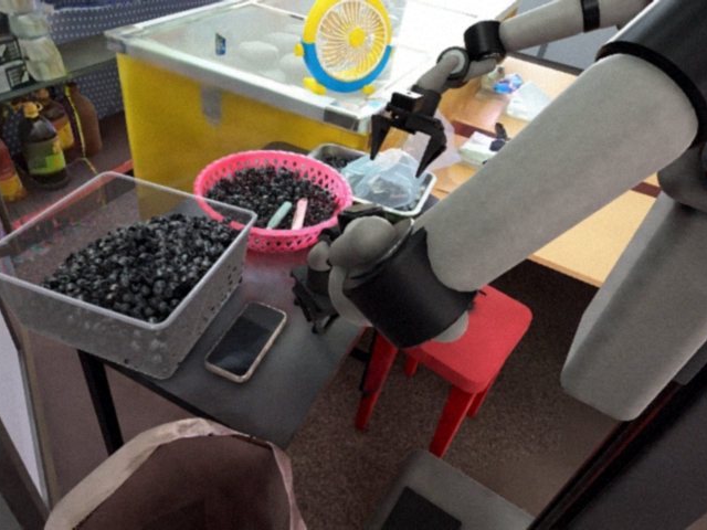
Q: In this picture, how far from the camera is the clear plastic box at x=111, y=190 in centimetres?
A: 90
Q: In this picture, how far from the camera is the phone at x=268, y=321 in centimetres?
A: 85
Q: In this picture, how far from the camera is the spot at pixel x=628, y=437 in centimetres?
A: 71
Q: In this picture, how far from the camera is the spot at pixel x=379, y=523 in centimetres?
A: 118
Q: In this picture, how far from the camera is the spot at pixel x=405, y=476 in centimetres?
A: 128
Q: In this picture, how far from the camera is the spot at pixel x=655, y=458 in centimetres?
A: 65
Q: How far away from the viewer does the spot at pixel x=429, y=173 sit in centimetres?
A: 126
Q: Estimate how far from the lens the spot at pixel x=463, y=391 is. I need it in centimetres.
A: 122
